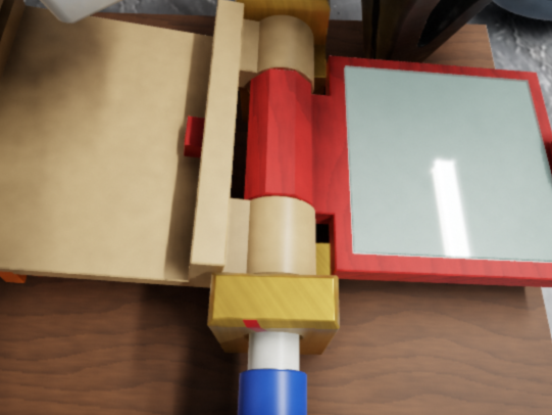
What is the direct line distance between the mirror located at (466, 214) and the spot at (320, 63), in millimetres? 54 millimetres
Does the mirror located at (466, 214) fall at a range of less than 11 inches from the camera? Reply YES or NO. YES
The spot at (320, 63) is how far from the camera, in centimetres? 12.8 centimetres
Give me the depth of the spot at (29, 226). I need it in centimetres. 10.0 centimetres
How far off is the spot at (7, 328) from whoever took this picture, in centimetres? 12.2 centimetres
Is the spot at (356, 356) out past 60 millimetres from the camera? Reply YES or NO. YES
